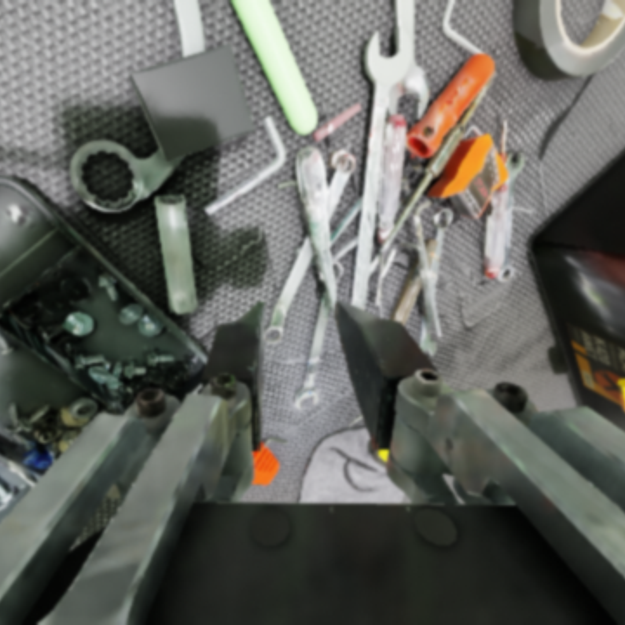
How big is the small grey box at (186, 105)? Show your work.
Real size ≈ 5.6 cm
Opposite edges: (146, 117), (242, 89)
Size in the image = √((242 - 146)² + (117 - 89)²) = 100 px
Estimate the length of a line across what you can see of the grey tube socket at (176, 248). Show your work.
Real size ≈ 7.3 cm
Opposite edges: (169, 196), (185, 314)
Size in the image = √((185 - 169)² + (314 - 196)²) = 119 px
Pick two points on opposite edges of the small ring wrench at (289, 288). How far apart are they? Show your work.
Real size ≈ 8.5 cm
Opposite edges: (269, 343), (308, 239)
Size in the image = √((308 - 269)² + (343 - 239)²) = 111 px
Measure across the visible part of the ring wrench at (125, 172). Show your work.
Real size ≈ 3.2 cm
Opposite edges: (120, 210), (128, 151)
Size in the image = √((128 - 120)² + (210 - 151)²) = 60 px
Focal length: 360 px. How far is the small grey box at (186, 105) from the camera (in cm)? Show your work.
Depth = focal length · real size / size in the image = 360 · 5.6 / 100 = 20.2 cm
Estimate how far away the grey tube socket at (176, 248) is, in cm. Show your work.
Depth = focal length · real size / size in the image = 360 · 7.3 / 119 = 22.1 cm
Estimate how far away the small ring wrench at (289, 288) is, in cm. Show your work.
Depth = focal length · real size / size in the image = 360 · 8.5 / 111 = 27.6 cm
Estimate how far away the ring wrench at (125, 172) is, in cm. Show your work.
Depth = focal length · real size / size in the image = 360 · 3.2 / 60 = 19.2 cm
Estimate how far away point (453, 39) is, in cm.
23.9
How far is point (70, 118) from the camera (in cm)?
19.0
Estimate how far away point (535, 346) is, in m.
0.39
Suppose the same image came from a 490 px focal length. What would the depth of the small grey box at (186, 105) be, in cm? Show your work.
Depth = focal length · real size / size in the image = 490 · 5.6 / 100 = 27.4 cm
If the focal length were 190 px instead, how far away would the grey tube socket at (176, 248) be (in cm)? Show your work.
Depth = focal length · real size / size in the image = 190 · 7.3 / 119 = 11.7 cm
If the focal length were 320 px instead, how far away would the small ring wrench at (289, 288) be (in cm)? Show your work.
Depth = focal length · real size / size in the image = 320 · 8.5 / 111 = 24.5 cm
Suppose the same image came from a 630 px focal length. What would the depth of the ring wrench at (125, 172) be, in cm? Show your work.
Depth = focal length · real size / size in the image = 630 · 3.2 / 60 = 33.6 cm
